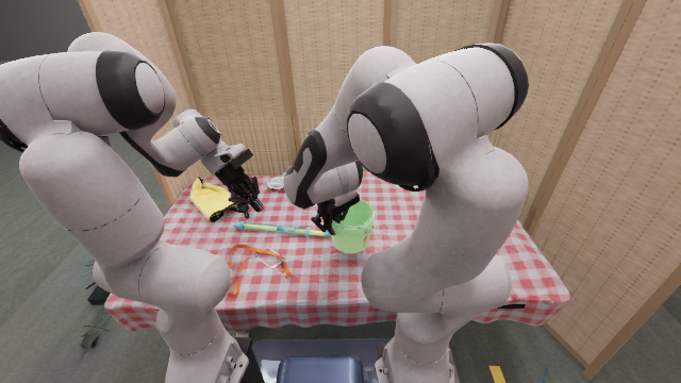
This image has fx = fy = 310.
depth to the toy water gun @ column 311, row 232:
114.1cm
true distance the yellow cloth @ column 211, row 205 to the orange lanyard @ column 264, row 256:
37.0cm
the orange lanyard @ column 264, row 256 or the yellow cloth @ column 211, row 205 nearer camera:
The orange lanyard
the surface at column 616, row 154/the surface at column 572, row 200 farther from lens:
The surface at column 572, row 200
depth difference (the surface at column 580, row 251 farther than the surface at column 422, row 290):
83.2cm
